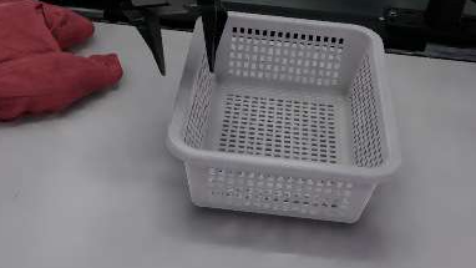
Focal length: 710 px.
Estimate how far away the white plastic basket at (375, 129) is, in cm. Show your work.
Physical span ≈ 26.8 cm
Opposite edges: (174, 104), (397, 128)
Apparent span = √((397 − 174)² + (128 − 104)²) = 224 px
Distance from the camera = focal length × physical span / apparent span = 710 × 26.8 / 224 = 84.9 cm
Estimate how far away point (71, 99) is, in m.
1.001
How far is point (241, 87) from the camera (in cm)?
108.6
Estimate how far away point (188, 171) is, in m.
0.828
